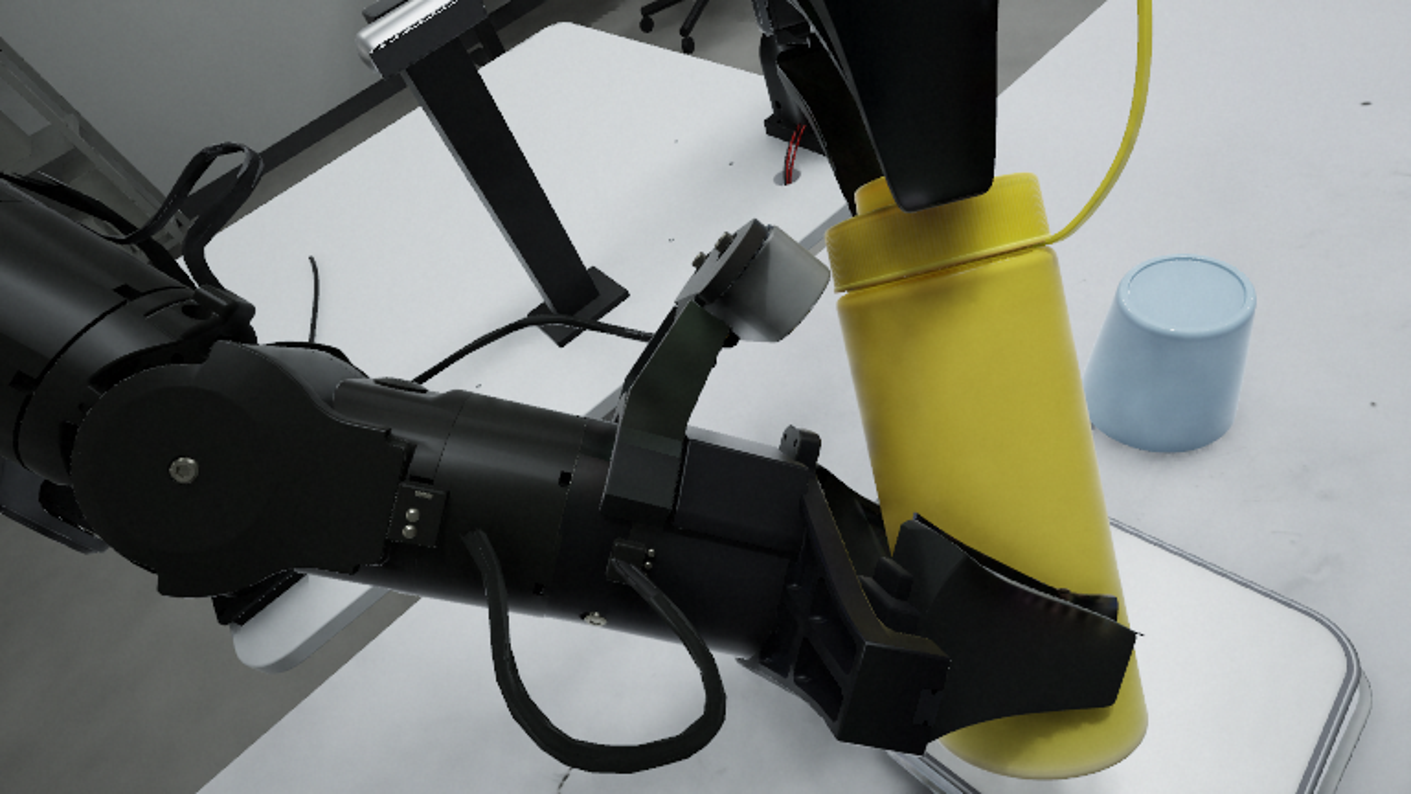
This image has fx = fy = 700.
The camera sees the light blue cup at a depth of 32.1 centimeters.
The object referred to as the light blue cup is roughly 10.2 centimeters long.
